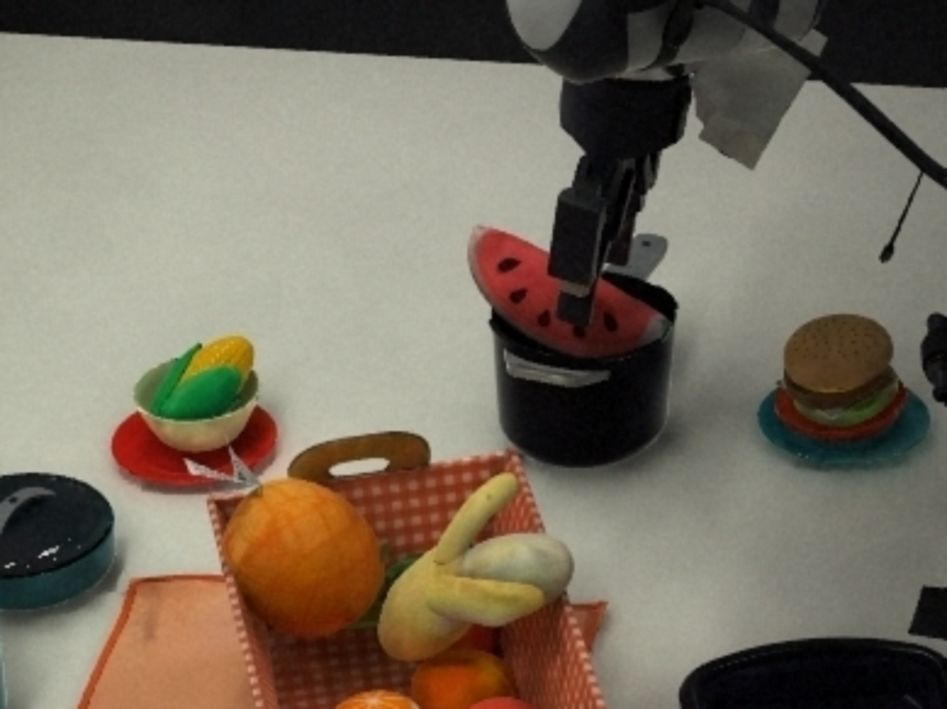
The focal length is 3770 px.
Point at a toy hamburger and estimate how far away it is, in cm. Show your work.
Location: (843, 349)
Edges: (841, 314), (841, 442)
Apparent size = 442 - 314 = 128 px
Real size ≈ 7.9 cm
Distance from the camera = focal length * real size / apparent size = 3770 * 7.9 / 128 = 232.7 cm
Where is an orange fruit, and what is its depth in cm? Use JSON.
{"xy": [305, 556], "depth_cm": 206.6}
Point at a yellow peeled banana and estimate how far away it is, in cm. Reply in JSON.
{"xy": [436, 595], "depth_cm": 204.4}
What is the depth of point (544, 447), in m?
2.31
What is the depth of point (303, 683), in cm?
214.6
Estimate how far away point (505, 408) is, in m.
2.33
